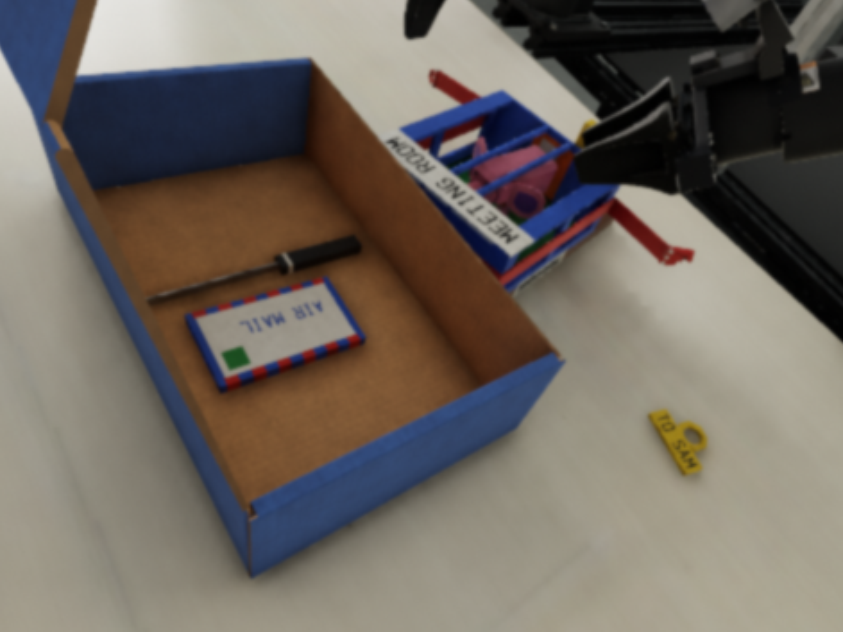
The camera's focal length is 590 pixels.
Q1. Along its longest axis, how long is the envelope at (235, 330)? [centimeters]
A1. 9.6 centimetres.

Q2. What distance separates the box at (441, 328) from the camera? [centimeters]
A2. 42.1 centimetres.

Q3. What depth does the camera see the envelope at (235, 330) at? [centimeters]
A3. 36.7 centimetres.

